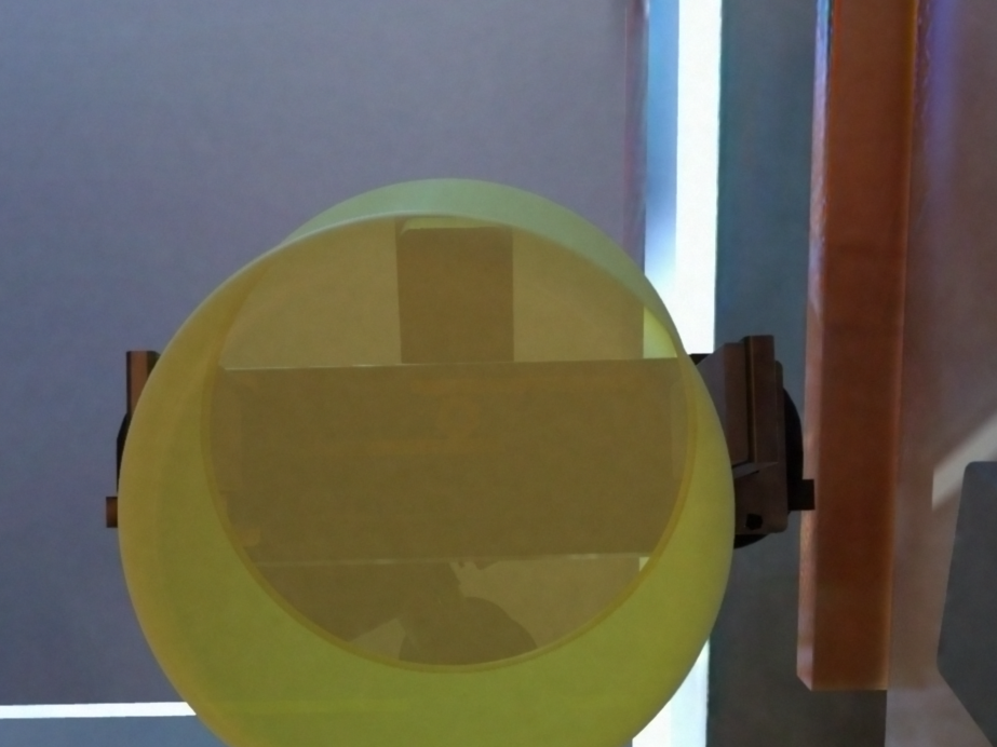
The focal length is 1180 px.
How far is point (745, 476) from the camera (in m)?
0.255
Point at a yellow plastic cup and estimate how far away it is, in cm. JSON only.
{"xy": [380, 476], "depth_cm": 10.6}
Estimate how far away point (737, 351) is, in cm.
17.3
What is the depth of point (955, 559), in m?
0.088
